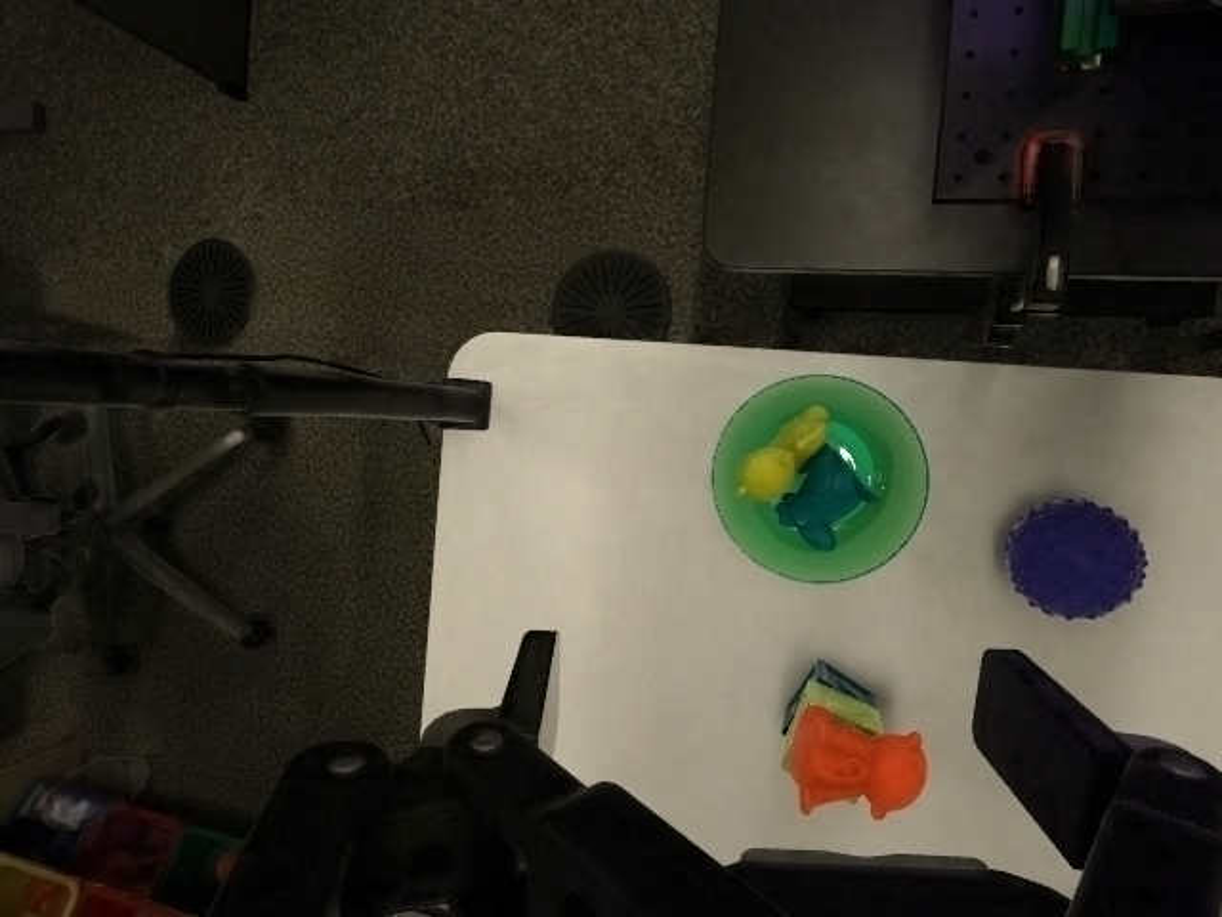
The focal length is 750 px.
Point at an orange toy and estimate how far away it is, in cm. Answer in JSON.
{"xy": [827, 753], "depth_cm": 48.1}
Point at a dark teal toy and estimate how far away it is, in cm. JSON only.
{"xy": [802, 511], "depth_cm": 58.0}
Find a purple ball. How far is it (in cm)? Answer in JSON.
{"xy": [1054, 568], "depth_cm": 50.3}
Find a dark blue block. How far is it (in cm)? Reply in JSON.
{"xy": [850, 688], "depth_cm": 59.0}
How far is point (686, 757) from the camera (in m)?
0.656
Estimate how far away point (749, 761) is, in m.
0.641
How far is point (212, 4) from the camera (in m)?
1.399
